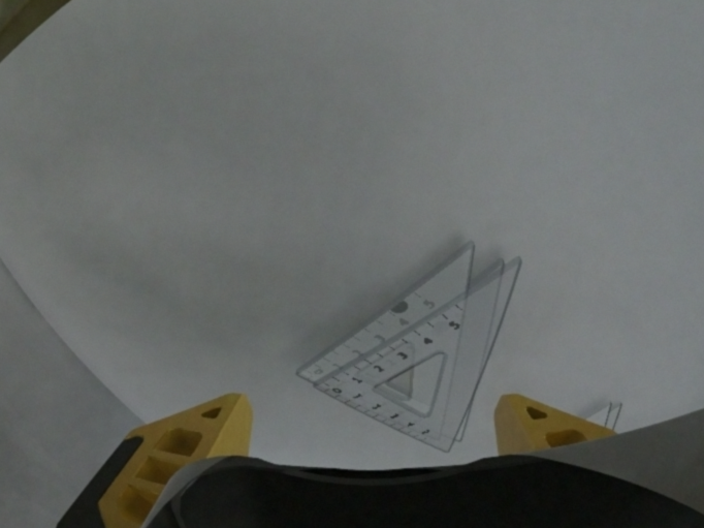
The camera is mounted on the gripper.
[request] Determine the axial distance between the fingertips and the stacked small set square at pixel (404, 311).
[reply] 16 mm
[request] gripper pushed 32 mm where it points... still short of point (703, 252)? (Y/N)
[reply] N
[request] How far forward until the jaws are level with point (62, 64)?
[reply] 23 mm
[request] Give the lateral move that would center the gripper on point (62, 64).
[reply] 80 mm left
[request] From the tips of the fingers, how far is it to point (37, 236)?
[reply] 129 mm
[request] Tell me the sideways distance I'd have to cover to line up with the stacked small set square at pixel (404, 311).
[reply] 9 mm right
